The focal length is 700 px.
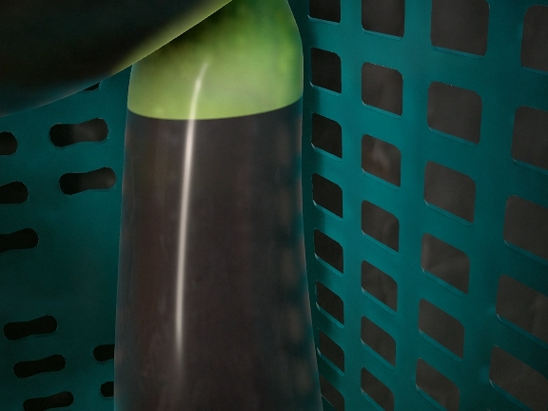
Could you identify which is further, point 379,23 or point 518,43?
point 379,23

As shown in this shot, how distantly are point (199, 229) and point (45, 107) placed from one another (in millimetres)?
37

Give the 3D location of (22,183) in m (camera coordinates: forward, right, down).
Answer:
(0.122, -0.045, -0.004)

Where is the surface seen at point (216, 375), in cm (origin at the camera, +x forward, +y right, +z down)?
(10.1, -0.8, 2.5)

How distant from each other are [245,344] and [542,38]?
0.088 metres

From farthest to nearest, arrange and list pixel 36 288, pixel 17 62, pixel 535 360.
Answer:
pixel 36 288
pixel 535 360
pixel 17 62

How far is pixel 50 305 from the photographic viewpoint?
0.416ft

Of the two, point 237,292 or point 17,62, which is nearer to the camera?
point 17,62

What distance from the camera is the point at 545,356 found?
8.2 centimetres

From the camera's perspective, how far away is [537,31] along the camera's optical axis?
140 millimetres

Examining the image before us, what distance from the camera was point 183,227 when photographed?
0.096 m

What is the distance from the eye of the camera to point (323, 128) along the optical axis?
0.443 feet

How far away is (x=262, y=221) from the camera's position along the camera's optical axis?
98mm

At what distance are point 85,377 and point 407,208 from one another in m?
0.075

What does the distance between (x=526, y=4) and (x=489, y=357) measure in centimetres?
4.4

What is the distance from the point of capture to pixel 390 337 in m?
0.161

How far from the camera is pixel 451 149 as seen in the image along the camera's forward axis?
0.086m
